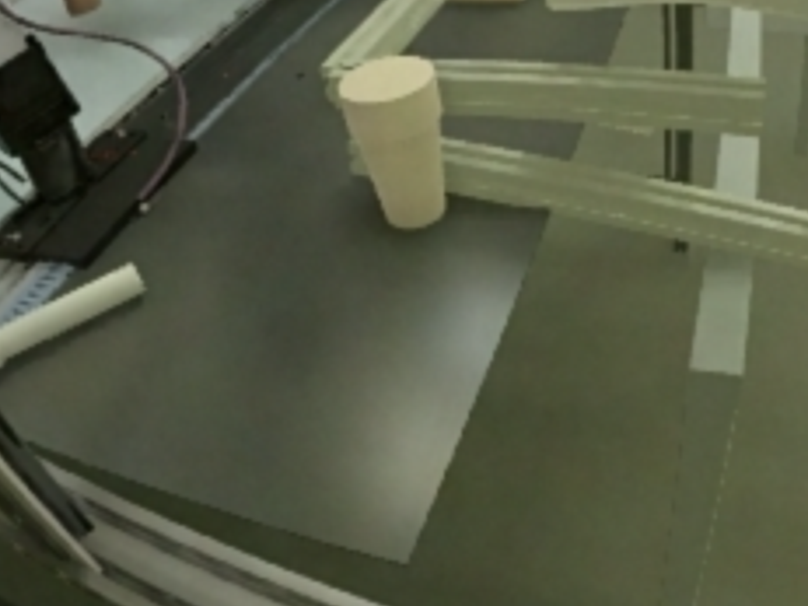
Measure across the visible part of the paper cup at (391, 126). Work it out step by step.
True size ≈ 12.6 cm
Endpoints: (388, 56), (396, 227)
Size in pixels = √((396 - 388)² + (227 - 56)²) = 171 px
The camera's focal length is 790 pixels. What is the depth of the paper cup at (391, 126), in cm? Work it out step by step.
Distance = focal length · true size / size in pixels = 790 · 12.6 / 171 = 58.2 cm
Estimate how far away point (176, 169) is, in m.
0.714
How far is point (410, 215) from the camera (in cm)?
57.7
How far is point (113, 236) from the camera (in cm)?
64.5
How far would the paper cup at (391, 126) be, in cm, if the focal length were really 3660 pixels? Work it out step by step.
Distance = focal length · true size / size in pixels = 3660 · 12.6 / 171 = 269.7 cm
